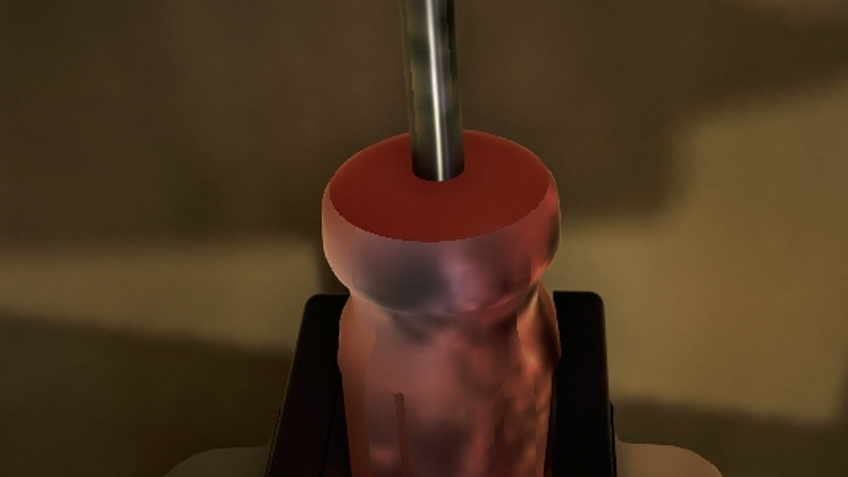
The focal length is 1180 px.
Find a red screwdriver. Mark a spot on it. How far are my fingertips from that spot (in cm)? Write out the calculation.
Where the fingertips would meet: pixel (456, 348), depth: about 16.7 cm
Red screwdriver: pixel (441, 230), depth: about 12.9 cm
Ahead = object depth - fingertip depth = 12.9 - 16.7 = -3.8 cm
Right of the fingertips: about 0.0 cm
Down from the fingertips: about -1.9 cm
Distance = sqrt(ahead^2 + right^2 + down^2) = sqrt((-3.8)^2 + 0.0^2 + (-1.9)^2) = 4.2 cm
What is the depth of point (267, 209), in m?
0.183
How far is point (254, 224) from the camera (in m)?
0.184
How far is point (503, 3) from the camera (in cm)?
17.2
